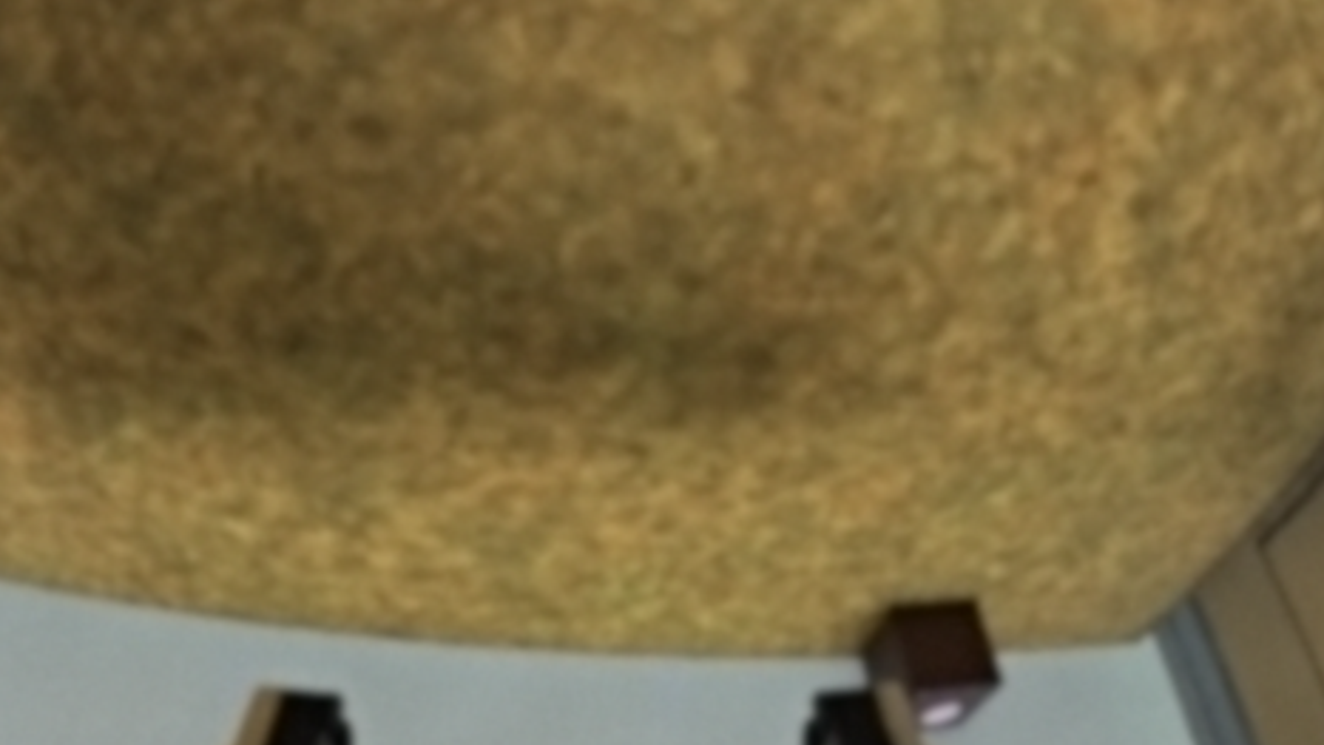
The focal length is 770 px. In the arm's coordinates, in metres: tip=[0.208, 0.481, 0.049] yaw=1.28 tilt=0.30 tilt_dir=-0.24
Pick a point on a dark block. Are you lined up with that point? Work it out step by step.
Dark block: pixel (941, 635)
Where the gripper would land: (571, 417)
Error right in the image ≈ 0.123 m
Error up in the image ≈ -0.089 m
Image right, in the arm's axes = (cos(yaw), sin(yaw)) = (cos(1.28), sin(1.28)) = (0.287, 0.958)
Image up, in the arm's axes = (-sin(yaw), cos(yaw)) = (-0.958, 0.287)
Move = error right · image right + error up · image up = 0.123 · (0.287, 0.958) + (-0.089) · (-0.958, 0.287) = (0.121, 0.092) m
Goal = tip + move = (0.208, 0.481) + (0.121, 0.092) = (0.329, 0.573) m
Length of the move = √(0.121² + 0.092²) = 0.152 m
Lined up (within 0.02 m)? 0.152 ≥ 0.02, so no
